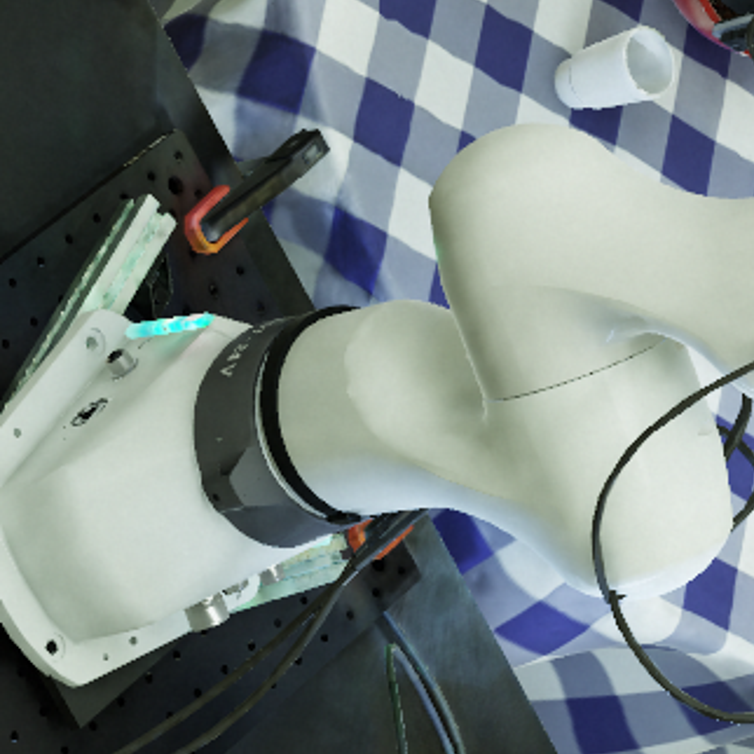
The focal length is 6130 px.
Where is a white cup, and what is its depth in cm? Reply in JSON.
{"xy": [631, 57], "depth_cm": 376.3}
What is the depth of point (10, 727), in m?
3.33
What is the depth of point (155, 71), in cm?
351.8
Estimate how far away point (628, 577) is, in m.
3.17
